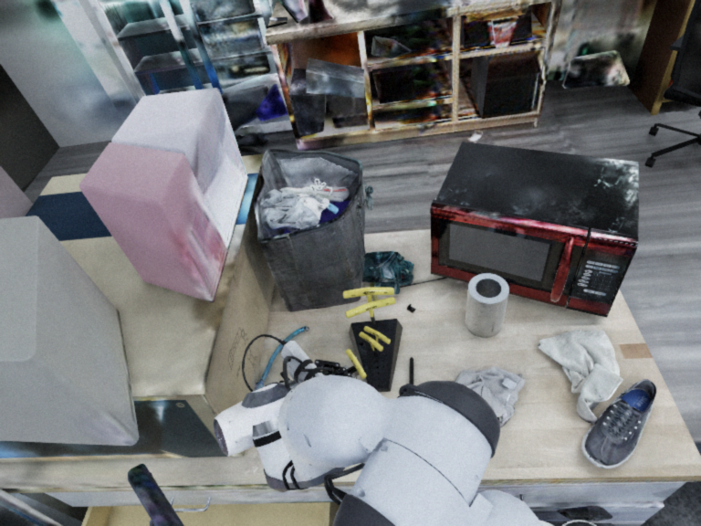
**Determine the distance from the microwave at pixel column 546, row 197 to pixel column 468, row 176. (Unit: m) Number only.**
0.211

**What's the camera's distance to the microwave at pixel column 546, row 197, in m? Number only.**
1.159

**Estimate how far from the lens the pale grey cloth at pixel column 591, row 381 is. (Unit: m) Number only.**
1.031

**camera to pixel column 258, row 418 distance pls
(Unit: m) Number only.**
0.775

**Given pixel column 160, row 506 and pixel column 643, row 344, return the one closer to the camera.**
pixel column 160, row 506

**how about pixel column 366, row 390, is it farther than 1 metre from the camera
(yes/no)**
No.

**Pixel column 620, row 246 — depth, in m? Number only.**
1.029

